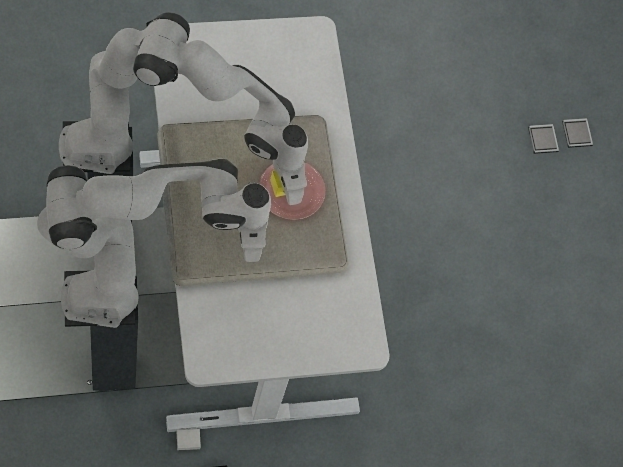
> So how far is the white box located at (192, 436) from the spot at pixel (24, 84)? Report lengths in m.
1.45
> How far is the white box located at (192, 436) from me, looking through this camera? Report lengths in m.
4.96
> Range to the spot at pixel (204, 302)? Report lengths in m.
4.42
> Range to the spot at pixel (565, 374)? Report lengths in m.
5.24
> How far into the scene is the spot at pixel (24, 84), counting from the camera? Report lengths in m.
5.45
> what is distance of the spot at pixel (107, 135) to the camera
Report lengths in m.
4.47
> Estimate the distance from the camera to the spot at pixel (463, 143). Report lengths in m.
5.57
